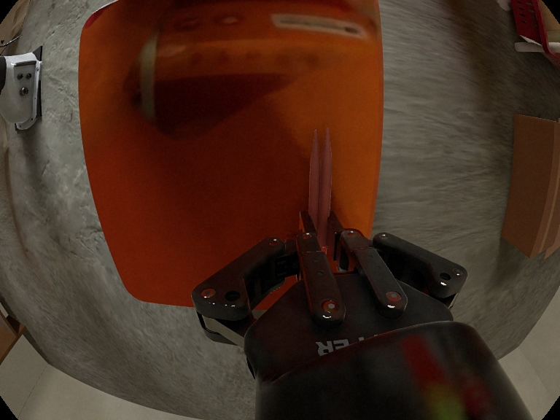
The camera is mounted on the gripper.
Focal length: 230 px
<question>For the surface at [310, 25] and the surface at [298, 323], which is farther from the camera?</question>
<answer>the surface at [310, 25]</answer>
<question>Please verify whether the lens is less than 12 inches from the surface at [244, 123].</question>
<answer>yes</answer>
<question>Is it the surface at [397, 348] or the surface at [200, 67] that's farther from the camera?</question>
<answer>the surface at [200, 67]</answer>
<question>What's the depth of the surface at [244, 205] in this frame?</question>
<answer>7.1 inches</answer>
